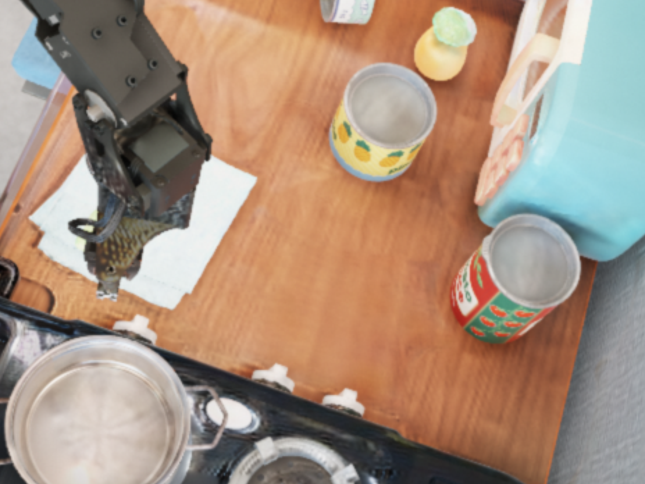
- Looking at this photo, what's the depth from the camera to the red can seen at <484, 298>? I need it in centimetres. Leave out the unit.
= 72.9
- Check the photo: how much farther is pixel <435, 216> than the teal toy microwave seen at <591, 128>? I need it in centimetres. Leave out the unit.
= 12.6
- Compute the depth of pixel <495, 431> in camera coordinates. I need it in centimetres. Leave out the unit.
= 75.6
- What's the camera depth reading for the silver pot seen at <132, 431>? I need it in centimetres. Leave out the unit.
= 65.9
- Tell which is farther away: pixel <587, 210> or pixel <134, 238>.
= pixel <587, 210>
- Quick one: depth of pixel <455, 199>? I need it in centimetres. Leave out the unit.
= 81.7
